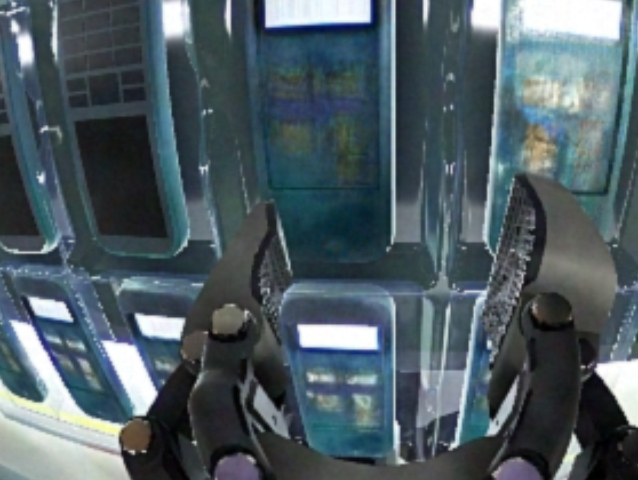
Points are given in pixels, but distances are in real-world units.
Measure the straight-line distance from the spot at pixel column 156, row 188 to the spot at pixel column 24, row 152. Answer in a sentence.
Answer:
I get 0.081 metres.
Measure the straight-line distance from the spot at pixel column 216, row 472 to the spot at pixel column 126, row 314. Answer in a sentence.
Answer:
I get 0.178 metres.
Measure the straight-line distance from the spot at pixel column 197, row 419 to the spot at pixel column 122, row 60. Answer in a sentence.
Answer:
I get 0.143 metres.
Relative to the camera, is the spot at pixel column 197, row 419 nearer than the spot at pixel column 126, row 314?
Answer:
Yep
